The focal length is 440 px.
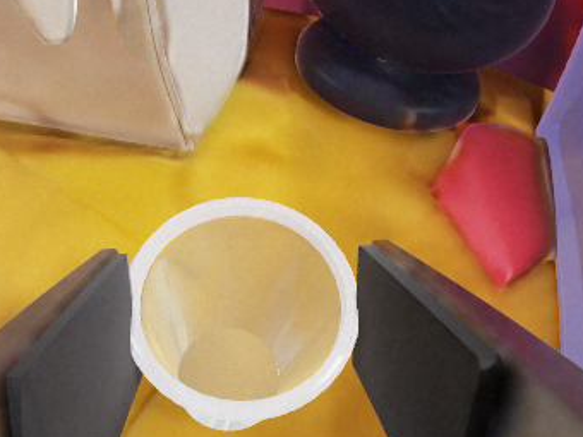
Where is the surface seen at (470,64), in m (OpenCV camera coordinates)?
(0.089, -0.078, 0.199)

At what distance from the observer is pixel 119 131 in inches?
7.36

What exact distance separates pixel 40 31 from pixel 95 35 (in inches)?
2.42

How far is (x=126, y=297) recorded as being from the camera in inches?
3.20

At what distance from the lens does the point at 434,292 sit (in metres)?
0.061

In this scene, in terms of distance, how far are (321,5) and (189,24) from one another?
0.075 metres

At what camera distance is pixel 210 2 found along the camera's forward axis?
6.27 inches

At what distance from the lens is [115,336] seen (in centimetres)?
7.2

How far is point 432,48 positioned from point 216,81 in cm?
10.3

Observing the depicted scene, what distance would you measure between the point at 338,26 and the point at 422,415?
7.47 inches

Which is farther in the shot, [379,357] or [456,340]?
[379,357]

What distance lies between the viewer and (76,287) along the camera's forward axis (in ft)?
0.203

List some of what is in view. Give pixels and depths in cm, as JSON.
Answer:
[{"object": "clear plastic cup", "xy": [264, 269], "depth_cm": 11.5}, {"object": "red pouch", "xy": [477, 175], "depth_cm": 19.5}]

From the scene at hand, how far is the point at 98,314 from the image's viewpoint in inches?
2.51

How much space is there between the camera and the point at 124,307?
7.9cm

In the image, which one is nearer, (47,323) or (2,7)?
(47,323)

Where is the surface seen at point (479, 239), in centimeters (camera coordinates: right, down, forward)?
(8.3, 0.8, 18.3)

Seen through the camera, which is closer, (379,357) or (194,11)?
(379,357)
